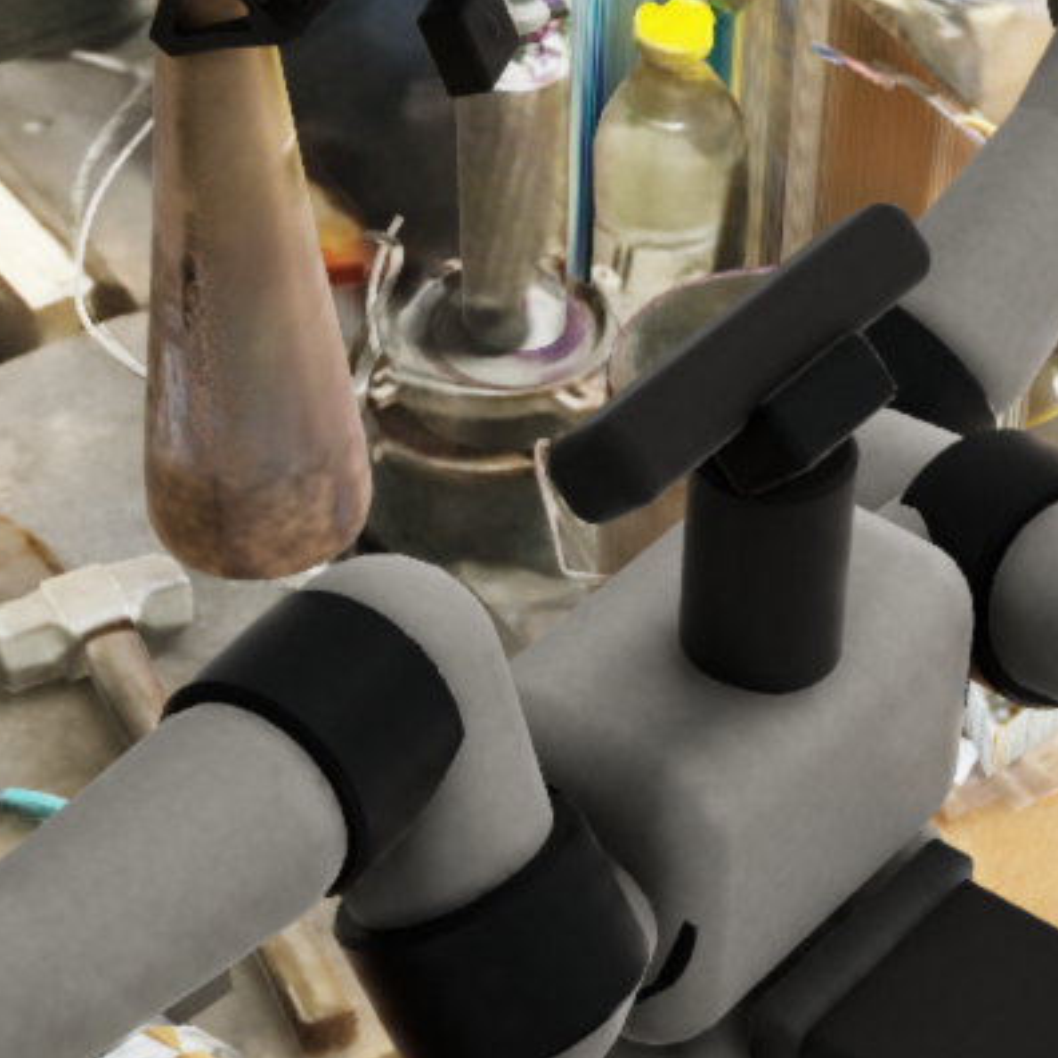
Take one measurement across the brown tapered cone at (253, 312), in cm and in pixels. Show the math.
Physical size ~ 8.4 cm
Edges: (149, 312), (335, 312)
Apparent size = 335 - 149 = 186 px
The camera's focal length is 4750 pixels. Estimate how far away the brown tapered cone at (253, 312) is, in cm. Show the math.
Depth = focal length * physical size / apparent size = 4750 * 8.4 / 186 = 214.5 cm
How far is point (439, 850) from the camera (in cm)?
160.1
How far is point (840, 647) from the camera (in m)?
1.711
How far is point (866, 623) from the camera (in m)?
1.732
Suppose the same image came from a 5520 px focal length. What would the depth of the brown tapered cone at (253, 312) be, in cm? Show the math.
Depth = focal length * physical size / apparent size = 5520 * 8.4 / 186 = 249.3 cm
